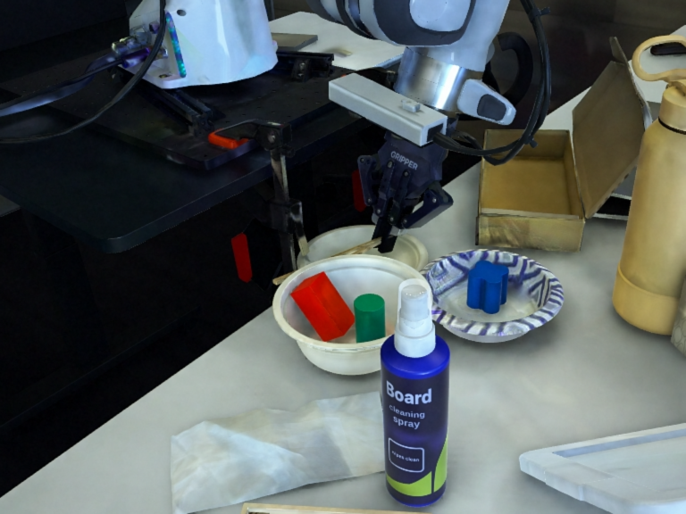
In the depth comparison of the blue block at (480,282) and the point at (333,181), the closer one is the blue block at (480,282).
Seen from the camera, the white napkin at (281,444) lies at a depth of 61 centimeters.
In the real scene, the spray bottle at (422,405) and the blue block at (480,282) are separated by 27 centimeters, point to point.
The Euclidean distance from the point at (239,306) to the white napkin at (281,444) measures 151 centimeters.
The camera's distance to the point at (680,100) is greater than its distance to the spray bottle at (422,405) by 12 centimeters.
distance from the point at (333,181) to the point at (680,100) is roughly 195 centimeters
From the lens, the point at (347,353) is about 66 centimeters away.
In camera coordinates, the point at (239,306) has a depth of 210 centimeters.
